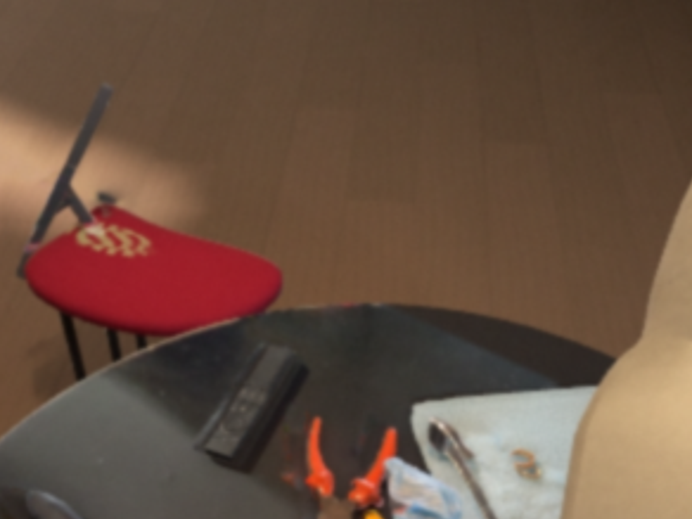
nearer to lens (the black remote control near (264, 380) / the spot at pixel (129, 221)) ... The black remote control near (264, 380)
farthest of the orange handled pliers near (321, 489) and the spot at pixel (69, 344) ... The spot at pixel (69, 344)
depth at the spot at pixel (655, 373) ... 0.488m
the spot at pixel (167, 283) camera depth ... 1.643m
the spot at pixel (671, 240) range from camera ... 0.554m
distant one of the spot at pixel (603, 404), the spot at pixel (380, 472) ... The spot at pixel (380, 472)
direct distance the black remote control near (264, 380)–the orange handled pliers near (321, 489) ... 0.162m
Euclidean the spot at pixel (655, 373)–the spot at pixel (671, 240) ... 0.101m
